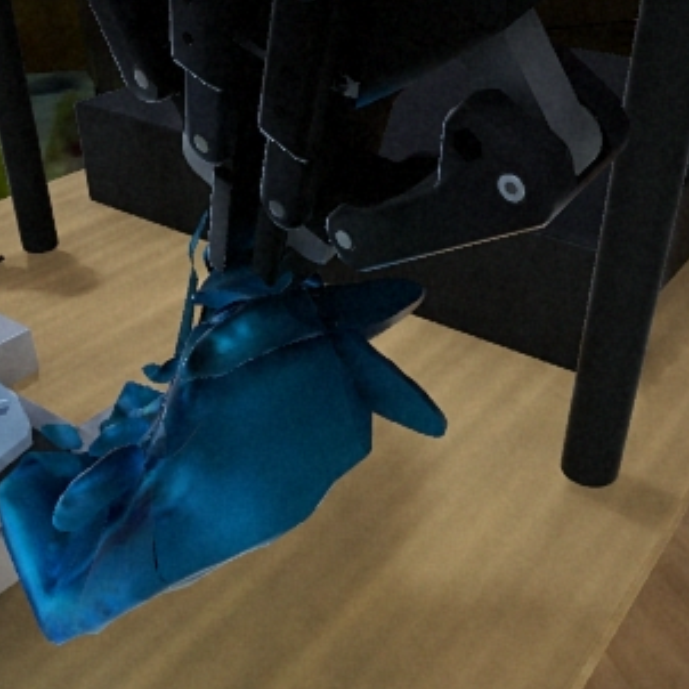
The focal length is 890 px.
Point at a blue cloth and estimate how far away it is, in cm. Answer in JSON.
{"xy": [201, 500], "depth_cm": 21.9}
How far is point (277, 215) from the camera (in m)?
0.191
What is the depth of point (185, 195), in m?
0.724
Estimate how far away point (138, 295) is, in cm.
66.2
